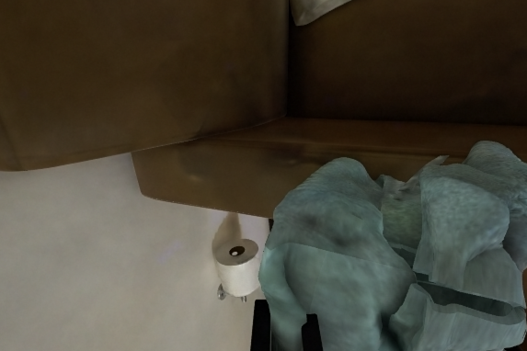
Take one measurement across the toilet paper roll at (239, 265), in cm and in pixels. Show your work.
Real span ≈ 15.5 cm
Edge pixels: (234, 239), (245, 295)
Apparent span = √((245 - 234)² + (295 - 239)²) = 57 px
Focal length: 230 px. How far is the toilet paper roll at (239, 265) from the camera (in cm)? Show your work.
Depth = focal length × real span / apparent span = 230 × 15.5 / 57 = 62.5 cm
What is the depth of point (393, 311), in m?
0.094
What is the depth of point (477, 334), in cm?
7.5
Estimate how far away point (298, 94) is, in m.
0.493
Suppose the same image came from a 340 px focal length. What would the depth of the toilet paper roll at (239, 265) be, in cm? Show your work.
Depth = focal length × real span / apparent span = 340 × 15.5 / 57 = 92.5 cm
